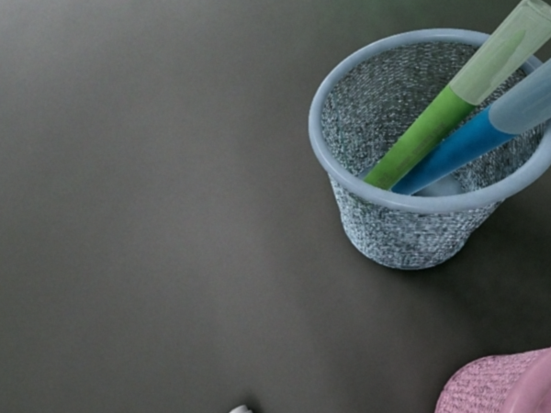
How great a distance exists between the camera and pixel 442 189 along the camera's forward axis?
19.3cm

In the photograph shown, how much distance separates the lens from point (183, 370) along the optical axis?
0.193 m

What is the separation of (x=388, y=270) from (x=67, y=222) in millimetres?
276

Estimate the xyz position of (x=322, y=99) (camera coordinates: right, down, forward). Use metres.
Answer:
(0.021, -0.046, 0.128)

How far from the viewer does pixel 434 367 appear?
6.12 inches

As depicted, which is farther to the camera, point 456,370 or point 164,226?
point 164,226

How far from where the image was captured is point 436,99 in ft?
0.416

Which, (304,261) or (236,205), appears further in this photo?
(236,205)

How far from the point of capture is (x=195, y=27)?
37.9 cm

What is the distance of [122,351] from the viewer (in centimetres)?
21.1

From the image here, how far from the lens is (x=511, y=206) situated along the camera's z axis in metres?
0.179

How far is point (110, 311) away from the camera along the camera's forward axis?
0.228 m

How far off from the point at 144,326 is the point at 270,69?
25.2 centimetres

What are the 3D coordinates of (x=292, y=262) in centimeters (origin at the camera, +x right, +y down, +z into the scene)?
(1.2, 3.7, 20.4)

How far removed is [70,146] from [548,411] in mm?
429

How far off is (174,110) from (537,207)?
31.3cm

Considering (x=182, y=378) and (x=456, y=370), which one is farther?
(x=182, y=378)

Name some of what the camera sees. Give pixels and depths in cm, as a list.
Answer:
- green marker (403, 159): 15.0 cm
- blue cup (405, 222): 11.4 cm
